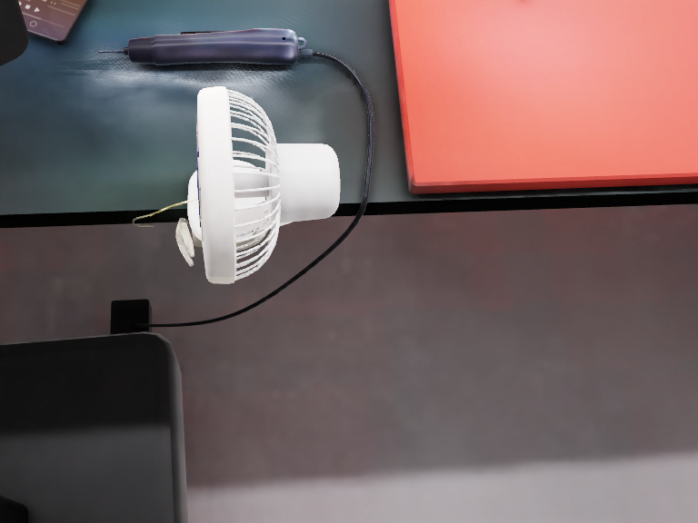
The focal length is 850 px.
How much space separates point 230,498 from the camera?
1521mm

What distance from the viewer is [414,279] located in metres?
1.710

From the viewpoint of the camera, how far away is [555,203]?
96.4 centimetres

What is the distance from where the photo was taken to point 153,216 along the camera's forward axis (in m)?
0.908

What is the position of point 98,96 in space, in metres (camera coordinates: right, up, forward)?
(-0.274, 0.180, 0.932)

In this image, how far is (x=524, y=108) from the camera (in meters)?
0.951

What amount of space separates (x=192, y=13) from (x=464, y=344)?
91.6 centimetres

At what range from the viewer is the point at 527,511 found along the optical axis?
1.563 m

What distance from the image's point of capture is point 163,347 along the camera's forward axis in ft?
4.429

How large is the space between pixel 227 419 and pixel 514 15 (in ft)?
3.006

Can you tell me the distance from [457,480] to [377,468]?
0.150 m

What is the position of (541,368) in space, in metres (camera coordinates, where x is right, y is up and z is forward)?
(0.376, -0.209, 1.667)

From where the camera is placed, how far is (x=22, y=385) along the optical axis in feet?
4.260

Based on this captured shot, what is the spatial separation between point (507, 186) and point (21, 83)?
1.776ft

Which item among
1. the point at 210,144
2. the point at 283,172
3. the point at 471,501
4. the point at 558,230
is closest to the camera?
the point at 210,144

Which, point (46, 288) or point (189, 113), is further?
point (46, 288)

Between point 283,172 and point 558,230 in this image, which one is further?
point 558,230
